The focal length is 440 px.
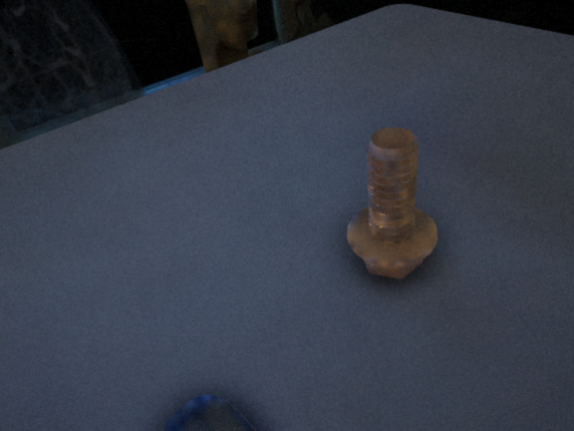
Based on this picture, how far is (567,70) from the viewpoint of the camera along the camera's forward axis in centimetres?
26.1

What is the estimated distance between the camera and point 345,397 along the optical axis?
12.7 centimetres

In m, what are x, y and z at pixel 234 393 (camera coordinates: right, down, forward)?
(-0.016, 0.054, 0.134)

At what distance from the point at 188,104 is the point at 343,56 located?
121 millimetres

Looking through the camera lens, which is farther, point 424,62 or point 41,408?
point 424,62

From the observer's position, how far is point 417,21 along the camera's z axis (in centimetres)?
36.4

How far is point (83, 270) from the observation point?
0.612ft

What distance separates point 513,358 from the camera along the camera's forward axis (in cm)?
12.8

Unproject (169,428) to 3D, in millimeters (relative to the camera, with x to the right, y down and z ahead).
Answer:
(-32, 58, 120)

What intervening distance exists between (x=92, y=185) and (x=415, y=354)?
0.19 meters

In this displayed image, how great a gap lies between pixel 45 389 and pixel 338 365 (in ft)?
0.32

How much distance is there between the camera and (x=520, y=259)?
0.512 ft

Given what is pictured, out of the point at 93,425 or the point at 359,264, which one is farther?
the point at 359,264

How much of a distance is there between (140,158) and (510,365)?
212 millimetres

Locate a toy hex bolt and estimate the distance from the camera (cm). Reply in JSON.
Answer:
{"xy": [408, 233], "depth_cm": 15.0}

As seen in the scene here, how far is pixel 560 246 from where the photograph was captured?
0.517 feet

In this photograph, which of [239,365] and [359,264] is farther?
[359,264]

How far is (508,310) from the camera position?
0.14 meters
